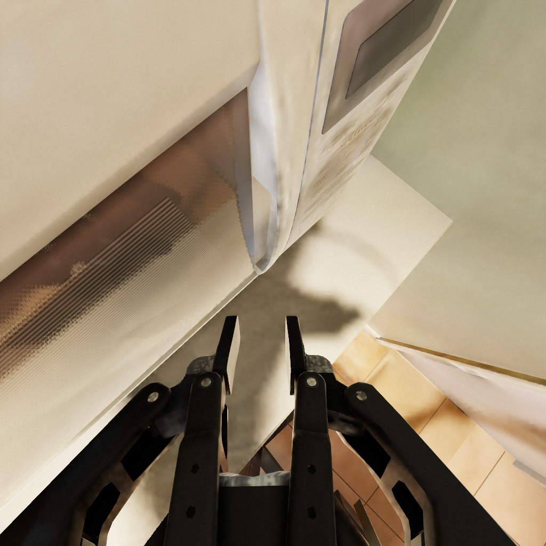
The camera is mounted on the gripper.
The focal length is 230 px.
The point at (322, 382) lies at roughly 9 cm from the camera.
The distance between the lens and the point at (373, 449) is 9 cm.
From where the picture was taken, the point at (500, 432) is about 97 cm away.
